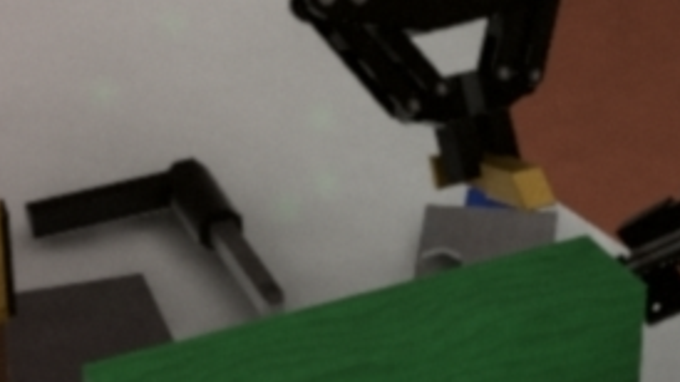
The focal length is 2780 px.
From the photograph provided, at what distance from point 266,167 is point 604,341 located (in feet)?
1.111

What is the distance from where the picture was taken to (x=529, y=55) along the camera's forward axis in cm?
86.2

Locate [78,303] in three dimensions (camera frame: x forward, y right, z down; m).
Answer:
(0.937, -0.088, 0.038)

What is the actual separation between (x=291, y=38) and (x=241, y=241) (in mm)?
188

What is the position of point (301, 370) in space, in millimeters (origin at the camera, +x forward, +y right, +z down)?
(682, -9, 44)

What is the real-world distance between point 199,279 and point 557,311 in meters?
0.283

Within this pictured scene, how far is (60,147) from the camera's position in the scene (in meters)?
1.053

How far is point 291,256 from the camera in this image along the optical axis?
98.2 cm

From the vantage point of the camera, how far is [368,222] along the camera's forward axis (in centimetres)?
100.4

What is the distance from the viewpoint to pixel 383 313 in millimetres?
705

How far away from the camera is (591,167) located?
8.514ft

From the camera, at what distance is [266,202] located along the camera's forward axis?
1.017 m

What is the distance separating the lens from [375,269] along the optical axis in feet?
3.198
